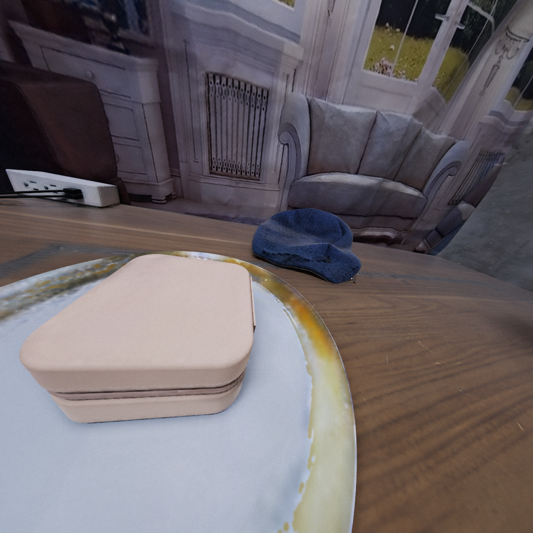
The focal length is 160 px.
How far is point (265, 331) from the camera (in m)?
0.153
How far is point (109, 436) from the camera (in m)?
0.077
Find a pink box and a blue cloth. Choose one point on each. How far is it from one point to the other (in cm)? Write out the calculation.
Pink box: pixel (133, 320), depth ~ 7.8 cm
Blue cloth: pixel (328, 255), depth ~ 28.9 cm
Gap across the image ~ 18.6 cm
Depth gap = 28.9 - 7.8 = 21.1 cm
Straight-line distance = sqrt(gap across the image**2 + depth gap**2) = sqrt(18.6**2 + 21.1**2) = 28.1 cm
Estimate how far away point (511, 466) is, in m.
0.103
